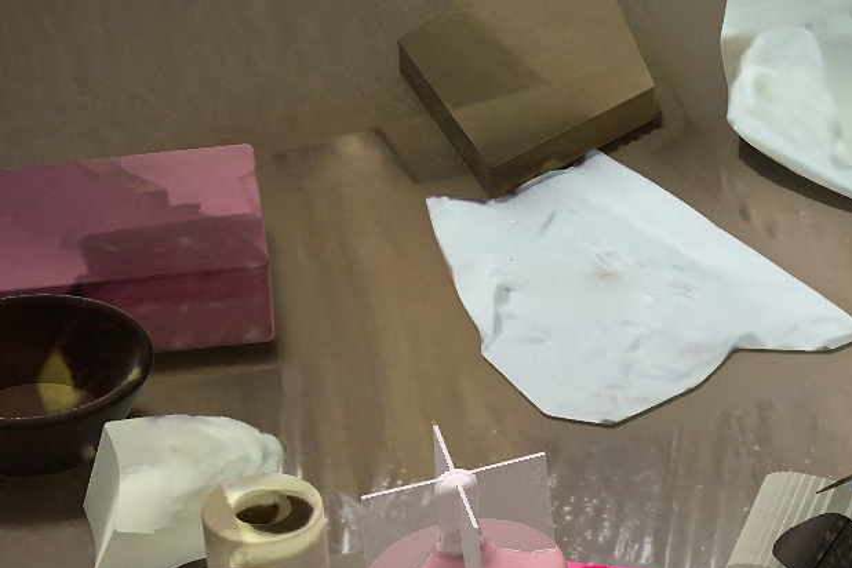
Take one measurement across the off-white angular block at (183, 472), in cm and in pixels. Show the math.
Physical size ≈ 6.7 cm
Edges: (179, 415), (191, 561)
Size in the image = sqrt((191 - 179)^2 + (561 - 415)^2) = 146 px
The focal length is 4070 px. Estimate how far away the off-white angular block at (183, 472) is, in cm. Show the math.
Depth = focal length * physical size / size in the image = 4070 * 6.7 / 146 = 186.8 cm
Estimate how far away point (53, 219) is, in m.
2.014
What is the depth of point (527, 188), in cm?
210.9
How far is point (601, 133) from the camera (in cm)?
214.3
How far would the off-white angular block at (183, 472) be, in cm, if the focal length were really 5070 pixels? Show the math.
Depth = focal length * physical size / size in the image = 5070 * 6.7 / 146 = 232.7 cm
